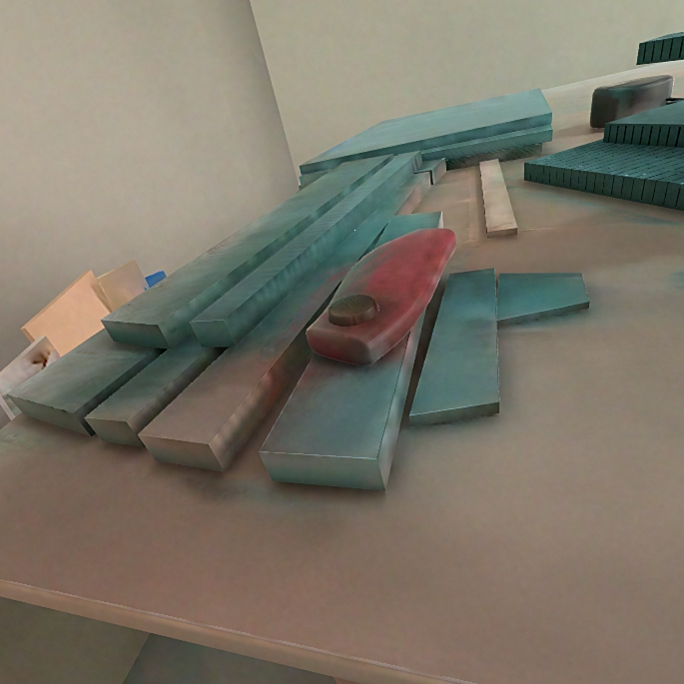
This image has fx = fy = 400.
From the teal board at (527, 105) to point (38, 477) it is 26 in.
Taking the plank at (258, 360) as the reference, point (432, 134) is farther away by 13 in.
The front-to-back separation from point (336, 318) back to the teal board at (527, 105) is 15 in.
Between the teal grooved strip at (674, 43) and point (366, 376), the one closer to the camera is point (366, 376).
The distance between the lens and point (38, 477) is 7 in.
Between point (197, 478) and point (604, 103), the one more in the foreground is point (197, 478).
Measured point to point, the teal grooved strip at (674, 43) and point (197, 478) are 19 in apart.
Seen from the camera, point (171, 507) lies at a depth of 6 in.
